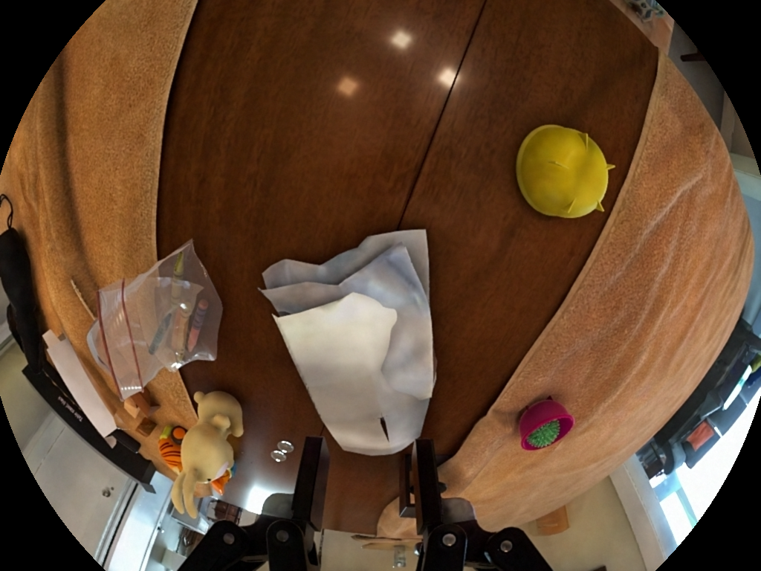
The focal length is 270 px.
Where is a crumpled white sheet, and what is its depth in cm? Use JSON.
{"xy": [371, 331], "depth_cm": 17.1}
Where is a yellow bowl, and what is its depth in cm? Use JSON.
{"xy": [554, 180], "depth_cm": 11.5}
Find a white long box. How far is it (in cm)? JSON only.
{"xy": [91, 392], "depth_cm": 20.2}
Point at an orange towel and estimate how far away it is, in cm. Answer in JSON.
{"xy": [628, 357], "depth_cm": 20.5}
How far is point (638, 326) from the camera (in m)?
0.184
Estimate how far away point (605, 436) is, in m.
0.294
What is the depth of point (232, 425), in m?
0.205
